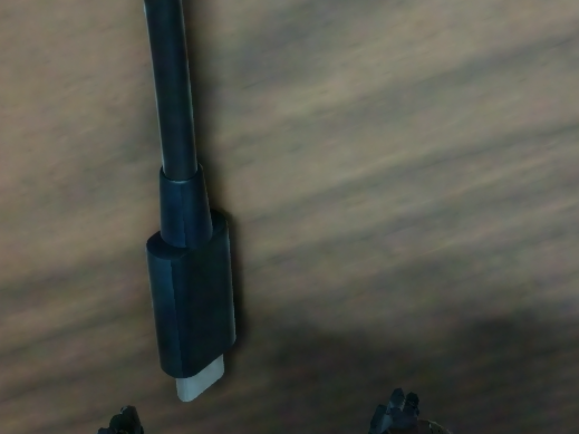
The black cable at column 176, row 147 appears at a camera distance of 14 centimeters.
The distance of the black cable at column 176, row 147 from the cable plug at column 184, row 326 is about 3 centimeters.
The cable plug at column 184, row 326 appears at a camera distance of 16 centimeters.
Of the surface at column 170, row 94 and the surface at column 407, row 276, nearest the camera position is the surface at column 170, row 94.
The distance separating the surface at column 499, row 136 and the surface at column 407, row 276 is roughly 3 centimeters.
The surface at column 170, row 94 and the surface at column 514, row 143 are 5 centimeters apart.
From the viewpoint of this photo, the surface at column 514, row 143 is 15 centimeters away.
